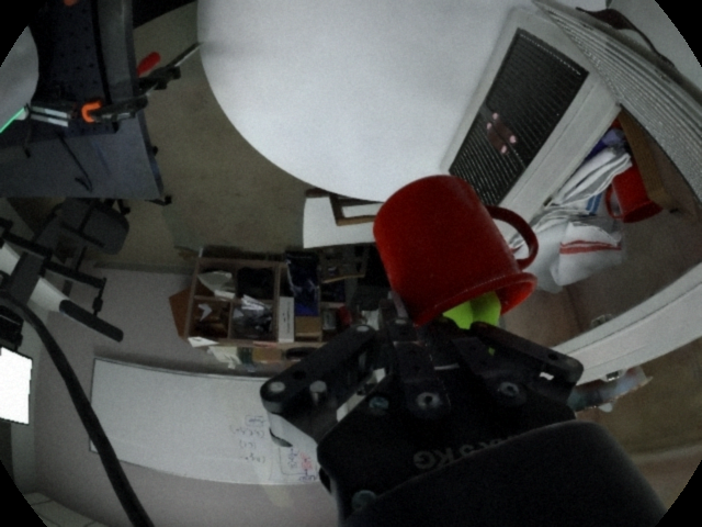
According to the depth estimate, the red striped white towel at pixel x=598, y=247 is 13.5 inches from the camera.
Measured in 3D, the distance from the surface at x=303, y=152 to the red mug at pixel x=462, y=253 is 23.2 inches.
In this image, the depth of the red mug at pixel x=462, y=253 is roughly 5.1 inches.
